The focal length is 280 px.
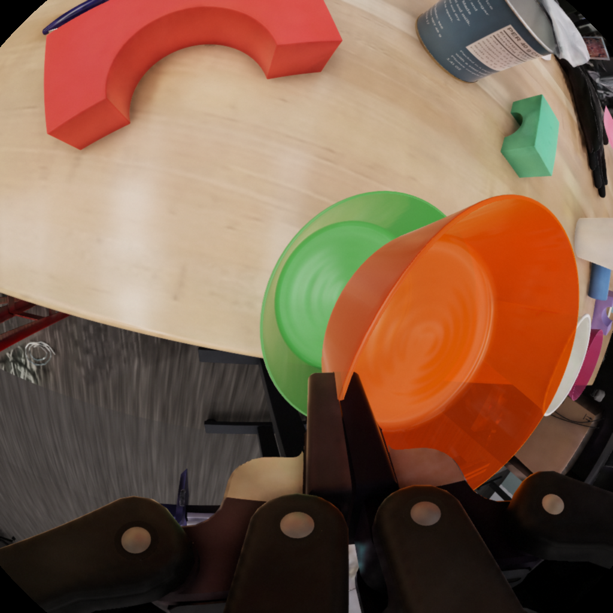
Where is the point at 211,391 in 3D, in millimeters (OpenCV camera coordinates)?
(-456, 407, 1235)

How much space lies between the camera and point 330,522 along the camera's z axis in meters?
0.025

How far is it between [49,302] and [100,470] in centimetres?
184.4

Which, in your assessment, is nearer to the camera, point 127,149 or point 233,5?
point 233,5

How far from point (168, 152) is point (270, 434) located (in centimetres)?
129.3

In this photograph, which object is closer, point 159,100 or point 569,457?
point 159,100

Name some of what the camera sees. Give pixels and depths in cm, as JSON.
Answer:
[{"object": "green block", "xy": [538, 123], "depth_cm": 13.4}, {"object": "grey can", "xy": [466, 42], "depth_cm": 10.2}]

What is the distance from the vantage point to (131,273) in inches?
5.18

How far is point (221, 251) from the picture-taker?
143 millimetres

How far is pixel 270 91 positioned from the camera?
0.123 m

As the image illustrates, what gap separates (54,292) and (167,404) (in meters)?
1.292

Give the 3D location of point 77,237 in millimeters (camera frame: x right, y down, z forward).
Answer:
(-130, -39, 116)

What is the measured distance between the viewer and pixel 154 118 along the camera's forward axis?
11.1 centimetres

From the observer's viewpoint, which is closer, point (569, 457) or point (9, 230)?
point (9, 230)

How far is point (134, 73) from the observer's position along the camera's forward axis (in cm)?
9.1

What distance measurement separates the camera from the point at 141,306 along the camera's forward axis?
0.138 m

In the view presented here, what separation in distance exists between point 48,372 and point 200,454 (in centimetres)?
95.7

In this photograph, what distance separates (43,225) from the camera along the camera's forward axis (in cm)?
10.6
